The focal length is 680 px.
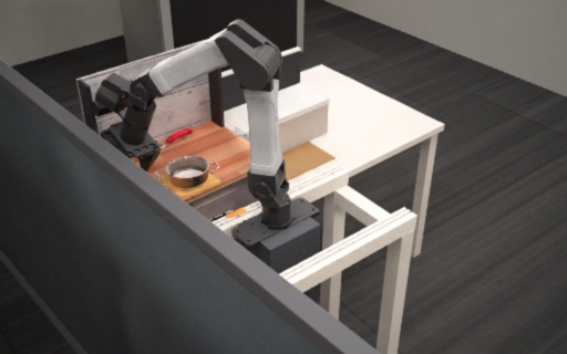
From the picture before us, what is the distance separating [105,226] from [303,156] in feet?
2.476

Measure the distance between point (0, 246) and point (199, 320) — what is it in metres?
1.433

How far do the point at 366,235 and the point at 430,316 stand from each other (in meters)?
0.941

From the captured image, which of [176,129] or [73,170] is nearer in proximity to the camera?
[73,170]

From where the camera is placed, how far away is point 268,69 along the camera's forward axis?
1.257 meters

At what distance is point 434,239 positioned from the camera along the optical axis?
2608 millimetres

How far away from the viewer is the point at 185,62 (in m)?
1.314

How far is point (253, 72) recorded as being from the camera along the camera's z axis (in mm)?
1257

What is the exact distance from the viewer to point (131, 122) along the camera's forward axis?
4.697ft

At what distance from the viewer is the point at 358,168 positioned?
2016 mm

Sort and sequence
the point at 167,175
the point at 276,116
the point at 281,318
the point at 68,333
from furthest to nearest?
the point at 68,333 → the point at 167,175 → the point at 276,116 → the point at 281,318

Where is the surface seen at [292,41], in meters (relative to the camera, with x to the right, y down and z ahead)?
(0.029, -0.422, 2.107)

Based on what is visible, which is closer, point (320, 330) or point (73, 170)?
point (320, 330)

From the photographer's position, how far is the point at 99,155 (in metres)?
1.333

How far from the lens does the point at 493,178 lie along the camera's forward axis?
9.679 feet

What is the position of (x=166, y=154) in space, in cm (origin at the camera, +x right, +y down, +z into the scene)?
(-29.6, -5.8, 171.5)

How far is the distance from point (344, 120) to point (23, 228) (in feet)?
3.499
